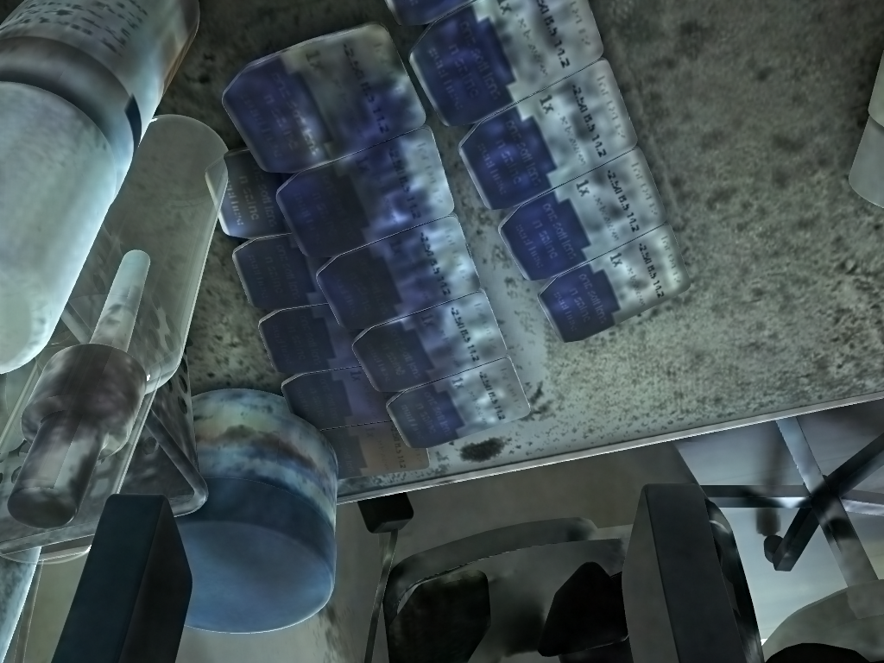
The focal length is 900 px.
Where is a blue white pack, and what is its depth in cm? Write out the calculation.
Location: (532, 104)
Edge pixels: (470, 175), (628, 113)
Apparent span = √((628 - 470)² + (175 - 113)²) = 170 px
Actual span ≈ 4.5 cm
Distance = focal length × actual span / apparent span = 900 × 4.5 / 170 = 23.8 cm
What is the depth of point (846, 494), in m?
1.669
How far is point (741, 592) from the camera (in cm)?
97.3
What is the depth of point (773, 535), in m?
1.913
